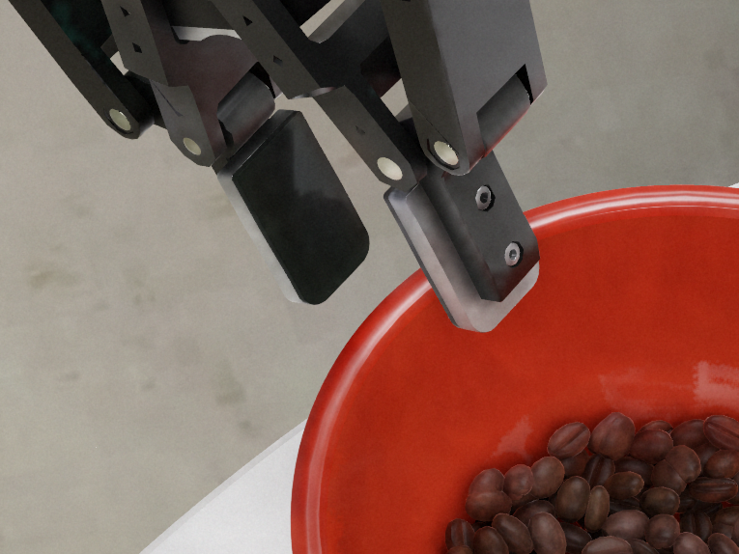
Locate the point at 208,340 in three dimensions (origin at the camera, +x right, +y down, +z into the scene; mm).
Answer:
(-89, 35, 1513)

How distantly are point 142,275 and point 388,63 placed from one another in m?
1.040

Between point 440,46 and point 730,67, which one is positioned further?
point 730,67

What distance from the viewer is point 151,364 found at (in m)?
1.503

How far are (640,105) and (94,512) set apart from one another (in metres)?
0.414

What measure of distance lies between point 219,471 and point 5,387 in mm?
130

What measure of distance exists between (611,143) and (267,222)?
105.8cm

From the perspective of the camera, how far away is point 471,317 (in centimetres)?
52.8

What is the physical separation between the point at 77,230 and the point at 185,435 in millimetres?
154

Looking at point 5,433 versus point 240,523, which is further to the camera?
point 5,433

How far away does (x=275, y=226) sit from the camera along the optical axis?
0.556 meters

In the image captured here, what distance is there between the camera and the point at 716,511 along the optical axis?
0.591 m

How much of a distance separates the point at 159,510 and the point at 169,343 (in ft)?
0.352

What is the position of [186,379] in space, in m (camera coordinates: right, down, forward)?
(-0.099, 0.056, 1.498)

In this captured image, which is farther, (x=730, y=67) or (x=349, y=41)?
(x=730, y=67)

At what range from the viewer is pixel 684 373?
0.600m

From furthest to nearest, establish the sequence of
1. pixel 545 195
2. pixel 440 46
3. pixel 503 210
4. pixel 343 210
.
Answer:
1. pixel 545 195
2. pixel 343 210
3. pixel 503 210
4. pixel 440 46

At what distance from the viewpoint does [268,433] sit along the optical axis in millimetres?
1477

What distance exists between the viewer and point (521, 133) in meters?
1.602

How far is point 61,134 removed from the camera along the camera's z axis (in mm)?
1599

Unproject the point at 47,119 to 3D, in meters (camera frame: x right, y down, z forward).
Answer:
(-0.188, -0.092, 1.606)

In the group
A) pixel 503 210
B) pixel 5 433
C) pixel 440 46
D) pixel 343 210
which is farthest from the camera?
pixel 5 433

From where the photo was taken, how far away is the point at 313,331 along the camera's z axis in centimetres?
151.7
